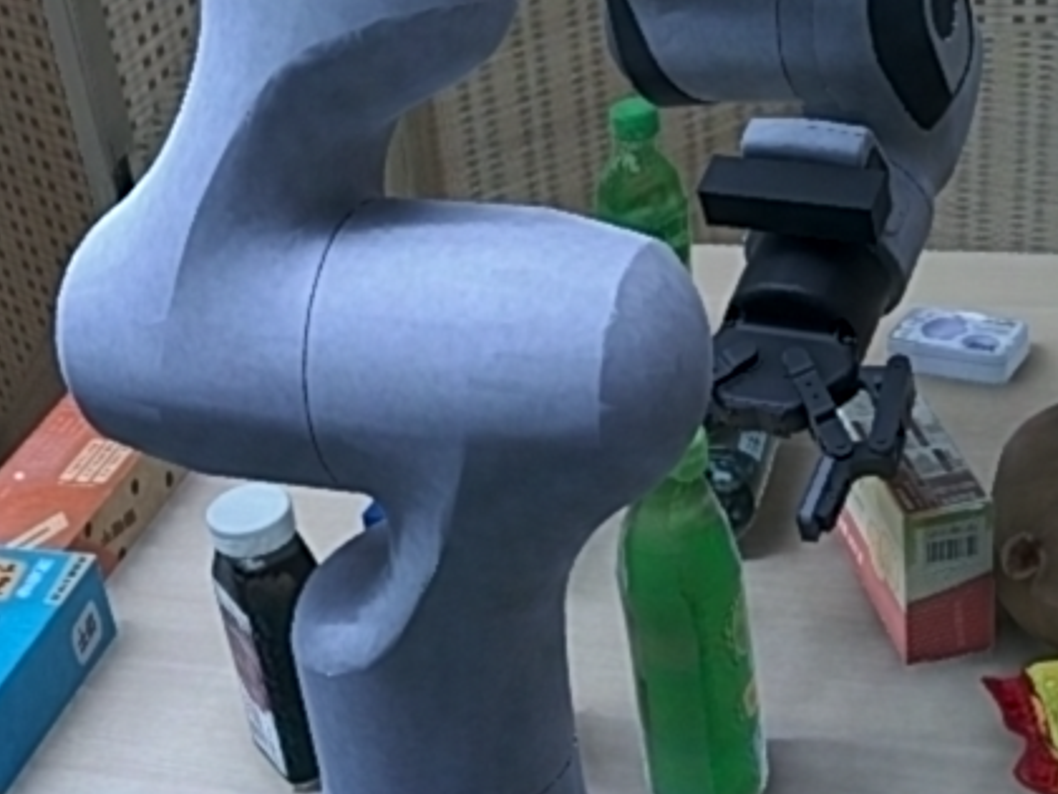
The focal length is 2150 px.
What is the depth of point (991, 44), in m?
2.235
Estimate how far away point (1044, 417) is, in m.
1.209
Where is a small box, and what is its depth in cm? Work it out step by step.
Position in the image: (968, 351)
Endpoints: (887, 336), (1027, 354)
Size in the image = sqrt((1027 - 887)**2 + (354 - 336)**2) = 141 px
Real size ~ 9.0 cm
Distance from the camera = focal length * real size / size in the image = 2150 * 9.0 / 141 = 137.2 cm
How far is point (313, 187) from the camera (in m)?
0.768
